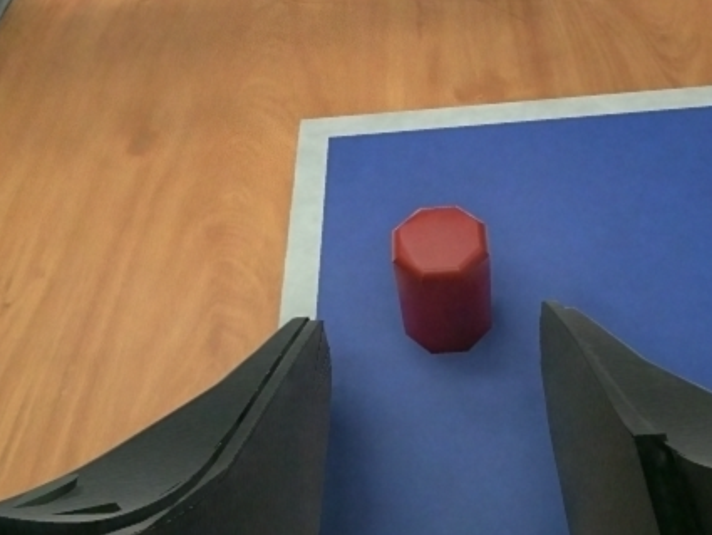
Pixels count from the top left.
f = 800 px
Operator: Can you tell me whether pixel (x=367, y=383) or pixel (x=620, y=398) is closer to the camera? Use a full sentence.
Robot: Between pixel (x=620, y=398) and pixel (x=367, y=383), the nearer to the camera turns out to be pixel (x=620, y=398).
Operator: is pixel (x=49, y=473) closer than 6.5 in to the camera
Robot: no
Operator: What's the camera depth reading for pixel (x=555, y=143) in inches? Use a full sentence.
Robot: Pixel (x=555, y=143) appears at a camera distance of 7.6 in.
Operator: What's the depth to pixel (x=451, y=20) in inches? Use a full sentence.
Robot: Looking through the camera, pixel (x=451, y=20) is about 16.8 in away.
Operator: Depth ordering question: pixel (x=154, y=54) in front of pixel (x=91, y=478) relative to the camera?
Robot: no
